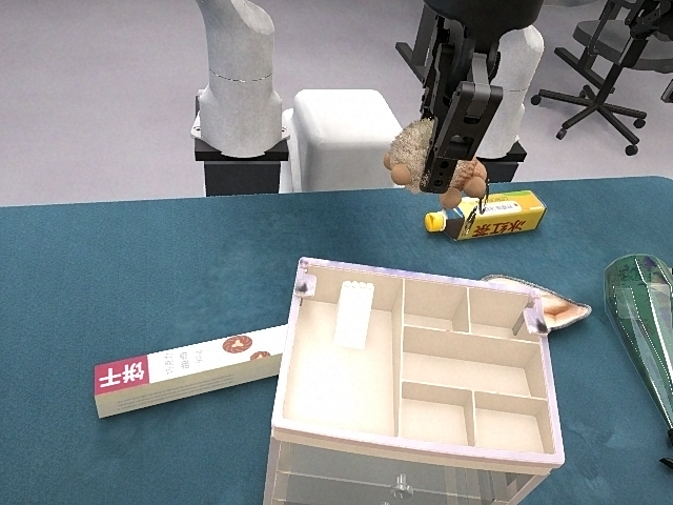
Straight-line distance, the long white box at pixel (x=161, y=379) to the plush keychain at pixel (x=412, y=139): 37.6 centimeters.
Checking the long white box at pixel (x=161, y=379) against the plush keychain at pixel (x=412, y=139), the one with less depth is the plush keychain.
Of the two, point (x=315, y=274) and point (x=468, y=457), the one nearest the camera is point (x=468, y=457).
As far as I can tell, point (x=333, y=391) is 39.5 centimeters from the camera.
The vector from point (x=248, y=72) to point (x=230, y=356) has a length of 48.2 centimeters.
